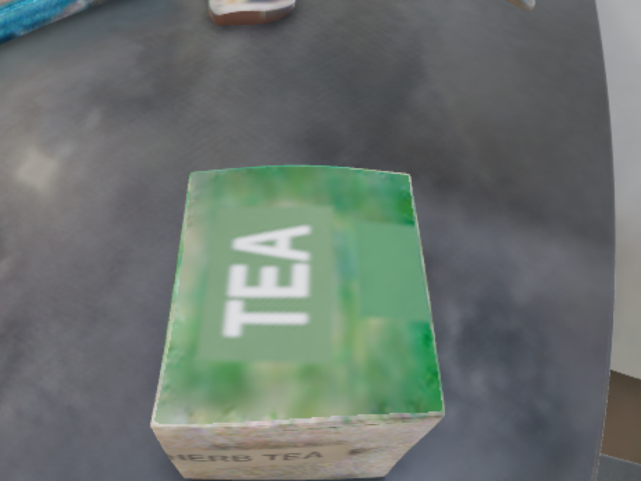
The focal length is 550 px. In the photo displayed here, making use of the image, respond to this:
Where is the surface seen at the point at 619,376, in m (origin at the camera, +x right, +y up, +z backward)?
(0.645, -0.281, -1.045)

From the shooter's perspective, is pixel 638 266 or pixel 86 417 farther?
pixel 638 266

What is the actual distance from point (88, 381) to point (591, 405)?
213 millimetres

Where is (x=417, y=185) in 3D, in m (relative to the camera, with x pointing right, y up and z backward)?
(0.050, 0.028, -0.280)

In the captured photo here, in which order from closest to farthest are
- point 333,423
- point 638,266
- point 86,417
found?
1. point 333,423
2. point 86,417
3. point 638,266

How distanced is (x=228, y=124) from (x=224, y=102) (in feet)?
0.064

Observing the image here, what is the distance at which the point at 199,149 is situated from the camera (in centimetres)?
28.3

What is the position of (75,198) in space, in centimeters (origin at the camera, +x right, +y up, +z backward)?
(-12.2, 2.2, -25.8)

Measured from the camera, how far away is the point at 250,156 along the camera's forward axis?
28.2cm

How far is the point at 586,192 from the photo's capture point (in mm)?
290

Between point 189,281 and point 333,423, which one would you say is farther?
point 189,281

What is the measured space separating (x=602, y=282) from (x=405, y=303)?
159 millimetres

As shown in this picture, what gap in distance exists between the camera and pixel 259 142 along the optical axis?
0.289 meters

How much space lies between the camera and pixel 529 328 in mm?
236

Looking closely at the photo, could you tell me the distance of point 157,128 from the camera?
0.290 metres

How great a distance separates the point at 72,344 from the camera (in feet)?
0.697

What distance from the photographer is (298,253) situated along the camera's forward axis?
156mm

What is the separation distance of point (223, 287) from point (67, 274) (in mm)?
119

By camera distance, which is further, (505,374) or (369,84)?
(369,84)

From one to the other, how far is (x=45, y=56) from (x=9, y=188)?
12.2 cm

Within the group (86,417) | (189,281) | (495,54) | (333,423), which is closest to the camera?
(333,423)

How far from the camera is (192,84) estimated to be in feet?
1.033

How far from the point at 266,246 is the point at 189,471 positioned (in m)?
0.084
